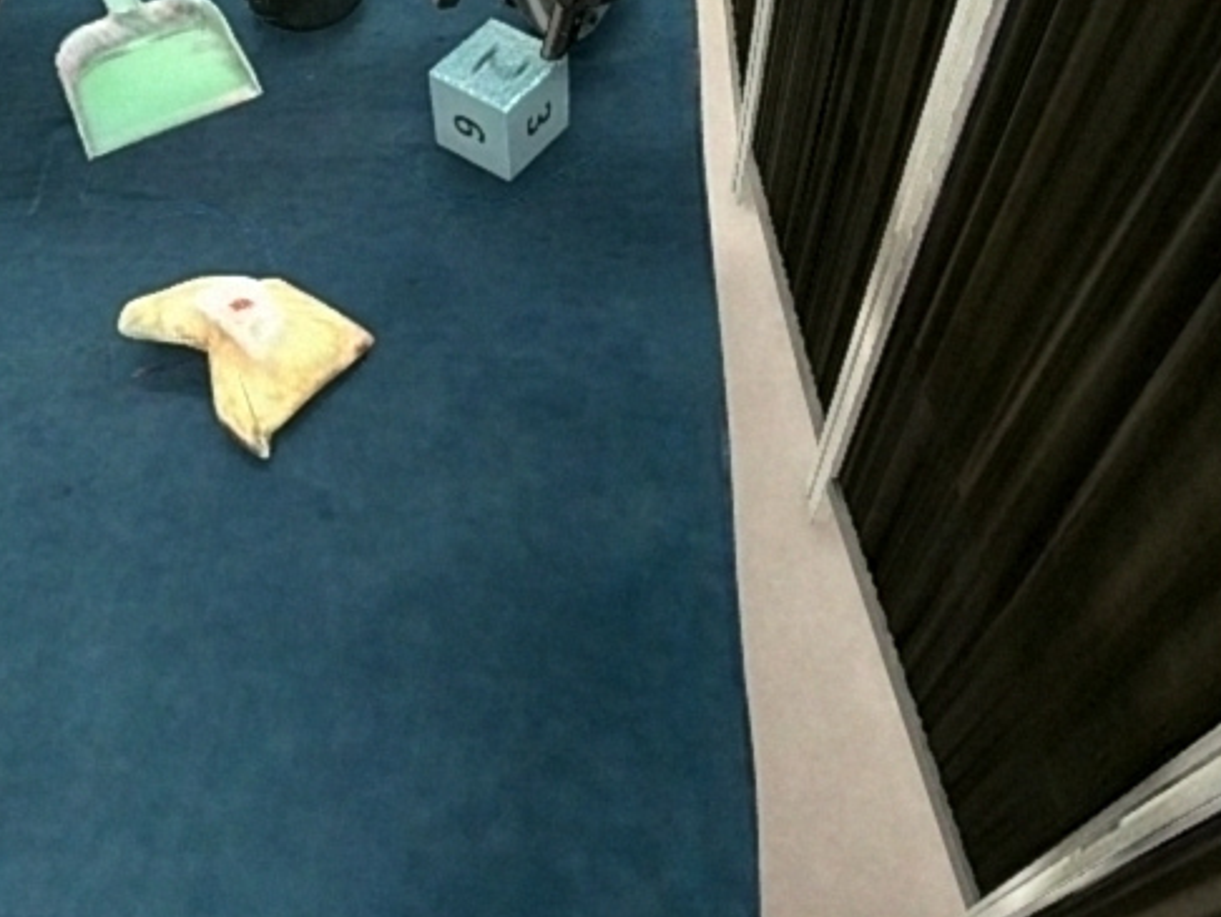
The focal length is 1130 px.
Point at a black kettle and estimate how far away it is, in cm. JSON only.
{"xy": [310, 8], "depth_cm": 89.6}
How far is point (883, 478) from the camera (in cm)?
114.7
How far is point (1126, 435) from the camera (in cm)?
70.3
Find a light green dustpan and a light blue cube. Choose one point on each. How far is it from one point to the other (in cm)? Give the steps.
Light green dustpan: pixel (114, 94), depth ≈ 89.8 cm
Light blue cube: pixel (496, 79), depth ≈ 76.6 cm
Gap in the image plane ≈ 29.8 cm
Depth gap = 89.8 - 76.6 = 13.2 cm
Straight-line distance = sqrt(gap in the image plane^2 + depth gap^2) = sqrt(29.8^2 + 13.2^2) = 32.6 cm
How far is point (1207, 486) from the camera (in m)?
0.63
